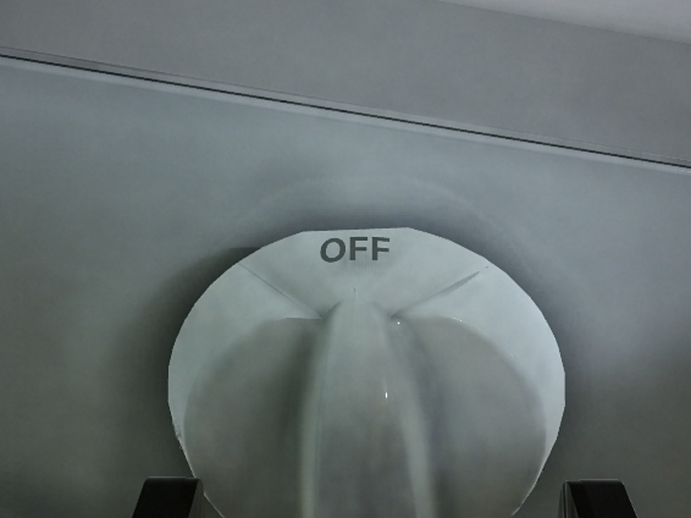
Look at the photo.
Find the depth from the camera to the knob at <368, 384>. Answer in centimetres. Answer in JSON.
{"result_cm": 11.6}

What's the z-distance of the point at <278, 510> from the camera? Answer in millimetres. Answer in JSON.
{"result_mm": 139}

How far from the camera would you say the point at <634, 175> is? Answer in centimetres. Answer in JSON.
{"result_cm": 13.6}

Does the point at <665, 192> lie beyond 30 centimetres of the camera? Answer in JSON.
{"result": false}

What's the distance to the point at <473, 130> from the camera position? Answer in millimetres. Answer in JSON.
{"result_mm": 134}

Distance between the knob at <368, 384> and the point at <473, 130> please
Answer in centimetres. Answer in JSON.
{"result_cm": 4.2}

